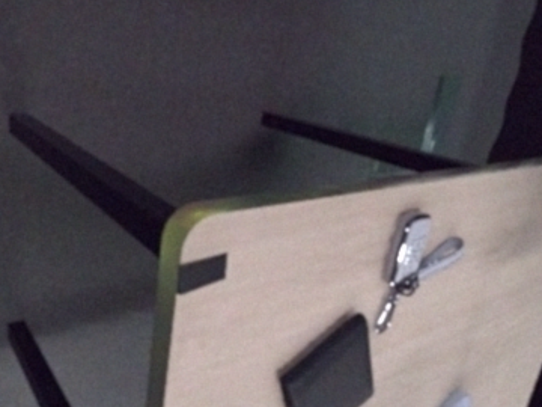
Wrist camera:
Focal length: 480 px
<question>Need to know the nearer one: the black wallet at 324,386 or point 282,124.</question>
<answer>Pretty sure it's the black wallet at 324,386.</answer>
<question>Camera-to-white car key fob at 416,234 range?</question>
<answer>Looks like 48.4 cm.</answer>
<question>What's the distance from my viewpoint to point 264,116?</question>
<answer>122.7 cm, roughly.</answer>
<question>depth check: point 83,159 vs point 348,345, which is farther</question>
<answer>point 83,159</answer>
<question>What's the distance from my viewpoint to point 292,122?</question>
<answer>Its depth is about 116.4 cm.</answer>
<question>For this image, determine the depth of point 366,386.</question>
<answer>Looks like 51.6 cm.</answer>
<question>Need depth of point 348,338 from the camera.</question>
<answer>Roughly 46.0 cm.</answer>
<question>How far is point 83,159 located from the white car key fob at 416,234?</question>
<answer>Just about 39.5 cm.</answer>
